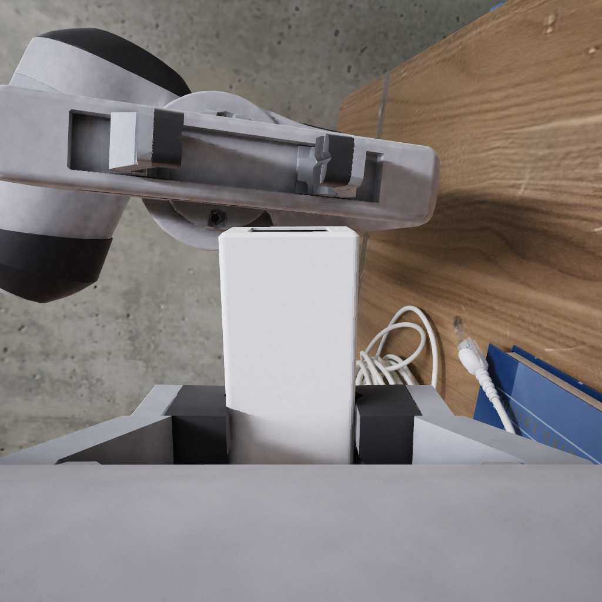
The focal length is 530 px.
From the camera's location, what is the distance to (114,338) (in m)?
0.87

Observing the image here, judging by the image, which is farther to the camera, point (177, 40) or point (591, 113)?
point (177, 40)

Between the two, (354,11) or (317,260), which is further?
(354,11)

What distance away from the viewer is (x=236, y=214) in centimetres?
28.6

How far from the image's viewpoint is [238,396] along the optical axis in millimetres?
83

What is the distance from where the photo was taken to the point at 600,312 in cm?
28.6

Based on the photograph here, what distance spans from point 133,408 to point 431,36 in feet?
2.59

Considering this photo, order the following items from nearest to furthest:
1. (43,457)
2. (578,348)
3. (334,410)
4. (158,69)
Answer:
1. (43,457)
2. (334,410)
3. (578,348)
4. (158,69)

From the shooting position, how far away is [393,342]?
56.3 centimetres

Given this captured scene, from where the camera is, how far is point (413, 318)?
0.52m

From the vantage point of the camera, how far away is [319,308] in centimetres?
8.0

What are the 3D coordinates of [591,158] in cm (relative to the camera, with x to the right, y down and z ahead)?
(16.6, -8.1, 30.2)

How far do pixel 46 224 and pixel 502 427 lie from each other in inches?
12.12

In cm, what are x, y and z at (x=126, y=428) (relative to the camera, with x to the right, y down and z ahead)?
(-2.4, 1.8, 7.4)

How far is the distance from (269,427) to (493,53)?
1.383ft

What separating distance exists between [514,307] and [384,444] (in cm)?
31.1

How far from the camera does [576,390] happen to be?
0.956 feet
